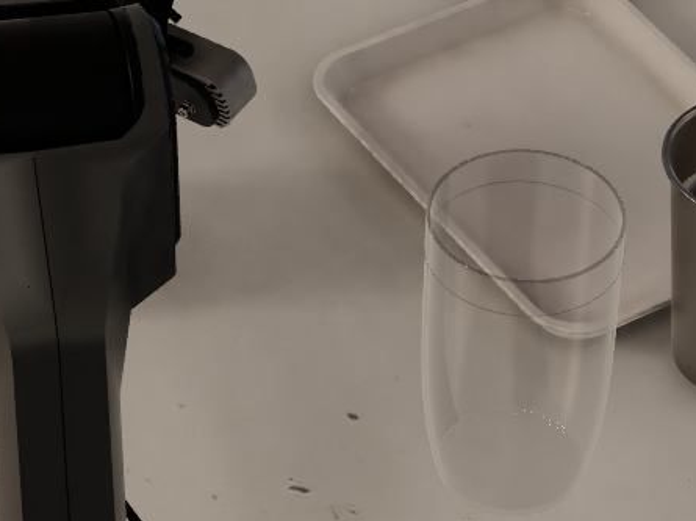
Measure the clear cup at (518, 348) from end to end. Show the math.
Actual size ≈ 16.7 cm
Endpoints: (509, 516), (530, 148)
Size in pixels = √((530 - 509)² + (516 - 148)²) = 369 px
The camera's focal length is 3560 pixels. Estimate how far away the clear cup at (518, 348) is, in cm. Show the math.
Distance = focal length · actual size / size in pixels = 3560 · 16.7 / 369 = 161.1 cm
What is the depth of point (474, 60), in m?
1.830
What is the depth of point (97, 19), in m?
1.145
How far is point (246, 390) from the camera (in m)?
1.657
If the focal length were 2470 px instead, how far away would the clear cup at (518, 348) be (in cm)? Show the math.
Distance = focal length · actual size / size in pixels = 2470 · 16.7 / 369 = 111.8 cm
